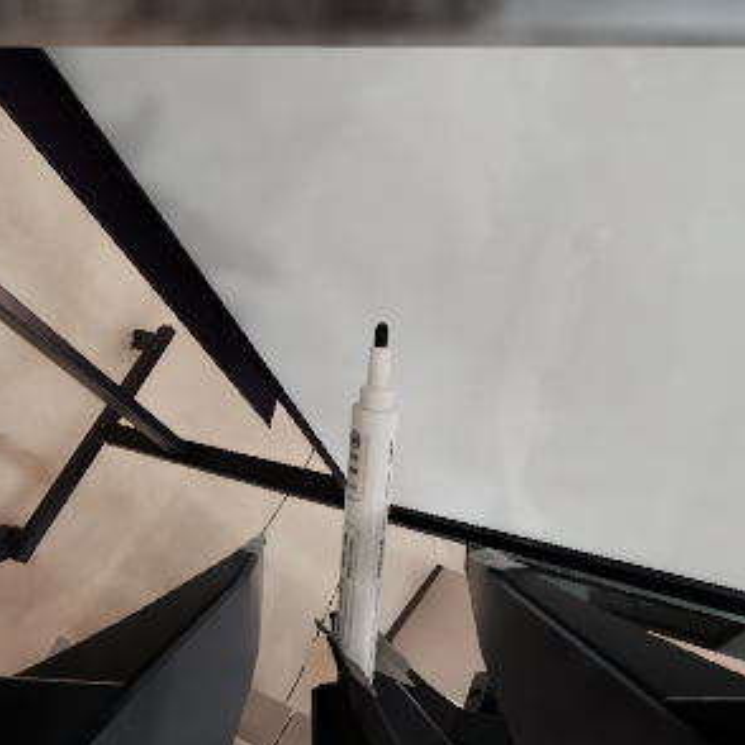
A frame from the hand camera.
Along the approach direction, how far is the whiteboard pen at column 356, row 604 past the fingertips? Answer in a sentence.
Answer: The forward distance from the fingertips along the tool axis to the whiteboard pen at column 356, row 604 is 40 millimetres.
How far must the end effector move forward until its tips are level with the spot at pixel column 6, row 105? Answer in a sentence.
Answer: The approach-axis offset between the TCP and the spot at pixel column 6, row 105 is 146 millimetres.
How far apart sideways are the gripper tips and the spot at pixel column 117, row 234, and in what direction? Answer in a sentence.
Answer: Centering the tool tip on the spot at pixel column 117, row 234 calls for a sideways translation of 140 millimetres left.
From the wrist camera's point of view, how high or low is the whiteboard pen at column 356, row 604 relative to the gripper's aim? Answer in a sentence.
Answer: In the tool frame, the up-or-down offset from the tool line to the whiteboard pen at column 356, row 604 is 38 millimetres down.
To point directly at the spot at pixel column 117, row 234, which way does the arm need to shift in the wrist camera view, upward or downward? Answer in a sentence.
Answer: Going by the hand-eye camera, the hand must shift toward the spot at pixel column 117, row 234 up.
Is the spot at pixel column 6, row 105 located at the right of the gripper, in this picture?
Answer: No.
How far in the gripper's pointing direction does the spot at pixel column 117, row 234 lie beyond the fingertips? Answer in a sentence.
Answer: The along-axis distance from the fingertips to the spot at pixel column 117, row 234 works out to 195 millimetres.
Gripper-frame vertical error to the spot at pixel column 6, row 105? Answer in a sentence.
Answer: Aligning the fingers with the spot at pixel column 6, row 105, as seen in the wrist camera, takes a vertical move of 154 millimetres up.
